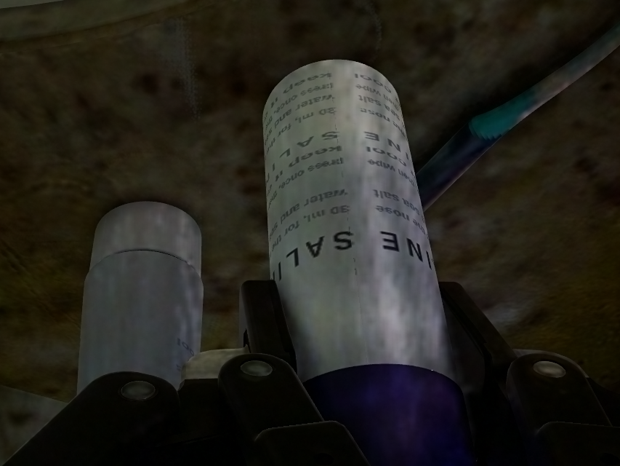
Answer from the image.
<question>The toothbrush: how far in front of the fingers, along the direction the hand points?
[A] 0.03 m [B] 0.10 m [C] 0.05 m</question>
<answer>C</answer>
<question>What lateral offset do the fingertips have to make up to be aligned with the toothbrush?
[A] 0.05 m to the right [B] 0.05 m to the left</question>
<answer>A</answer>
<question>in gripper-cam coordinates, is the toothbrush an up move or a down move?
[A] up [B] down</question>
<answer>A</answer>
